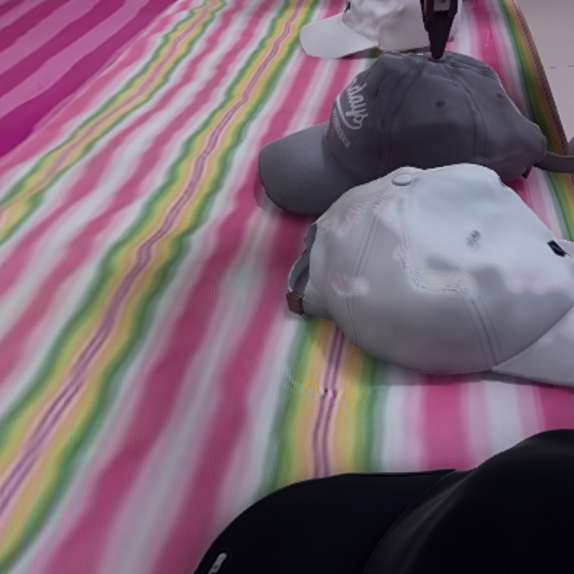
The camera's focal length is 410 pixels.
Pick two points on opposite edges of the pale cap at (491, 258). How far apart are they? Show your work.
True size ~ 13.0 cm
Endpoints: (481, 370), (499, 177)
Size in the image = sqrt((499 - 481)**2 + (370 - 177)**2) = 194 px
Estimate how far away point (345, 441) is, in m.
0.262
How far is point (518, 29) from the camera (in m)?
0.694
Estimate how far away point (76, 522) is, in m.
0.248
